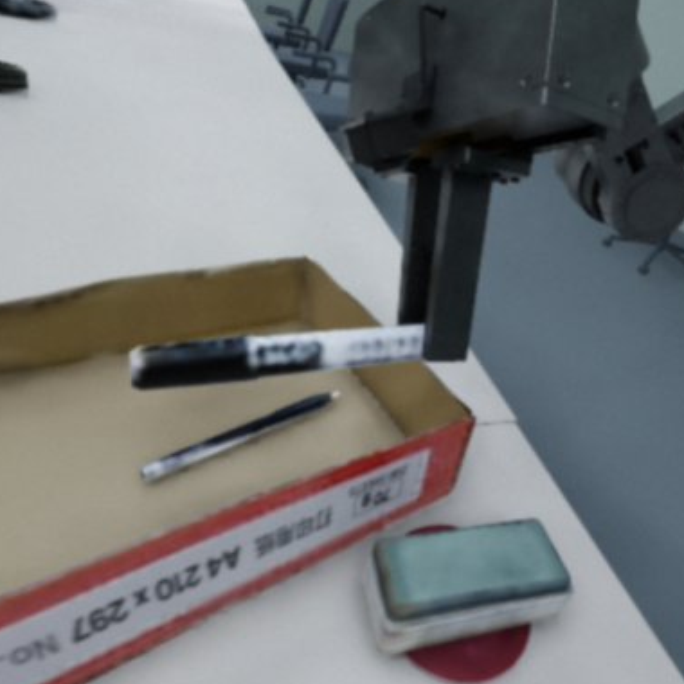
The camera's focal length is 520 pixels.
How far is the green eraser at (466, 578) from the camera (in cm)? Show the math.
True size ~ 11.1 cm
Edges: (365, 601), (559, 557)
Size in the image = sqrt((559 - 365)**2 + (601 - 557)**2) = 199 px
Distance = focal length * true size / size in the image = 520 * 11.1 / 199 = 29.0 cm
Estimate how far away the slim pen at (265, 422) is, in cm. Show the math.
True size ~ 14.5 cm
Edges: (140, 475), (339, 392)
Size in the image = sqrt((339 - 140)**2 + (475 - 392)**2) = 216 px
Distance = focal length * true size / size in the image = 520 * 14.5 / 216 = 34.9 cm
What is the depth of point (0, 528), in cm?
27.6
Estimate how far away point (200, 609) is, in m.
0.257
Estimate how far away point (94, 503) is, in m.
0.300
